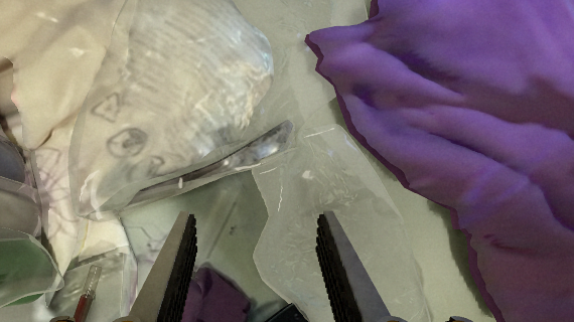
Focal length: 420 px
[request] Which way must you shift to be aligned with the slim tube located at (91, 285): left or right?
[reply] left
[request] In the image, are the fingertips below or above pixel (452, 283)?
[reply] above
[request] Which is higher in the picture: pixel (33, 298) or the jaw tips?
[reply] the jaw tips
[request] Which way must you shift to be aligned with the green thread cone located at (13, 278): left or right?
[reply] left
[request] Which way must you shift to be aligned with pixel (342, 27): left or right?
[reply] right
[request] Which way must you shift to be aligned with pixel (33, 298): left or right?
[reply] left
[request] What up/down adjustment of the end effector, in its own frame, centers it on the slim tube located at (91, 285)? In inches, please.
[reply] down 3.4 inches
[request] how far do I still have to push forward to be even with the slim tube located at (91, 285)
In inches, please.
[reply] 3.1 inches
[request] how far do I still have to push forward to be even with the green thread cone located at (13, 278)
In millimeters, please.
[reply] 34 millimeters
